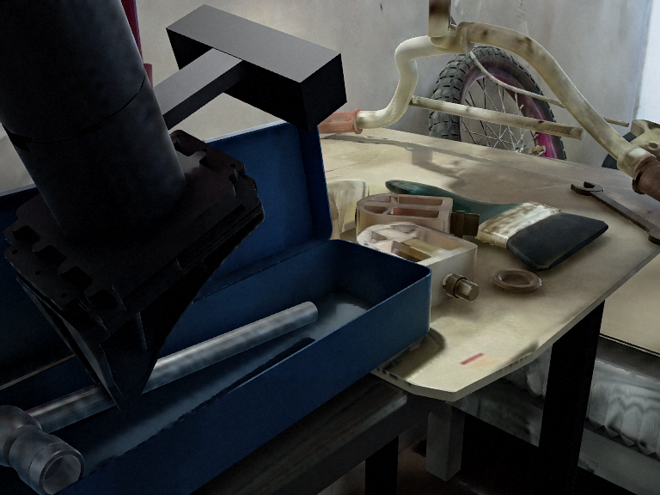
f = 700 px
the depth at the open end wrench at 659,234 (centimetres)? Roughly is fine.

about 61 centimeters

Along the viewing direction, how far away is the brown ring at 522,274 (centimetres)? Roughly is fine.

about 54 centimeters

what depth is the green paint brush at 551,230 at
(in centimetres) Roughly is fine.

about 59 centimeters

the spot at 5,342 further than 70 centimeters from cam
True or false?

false

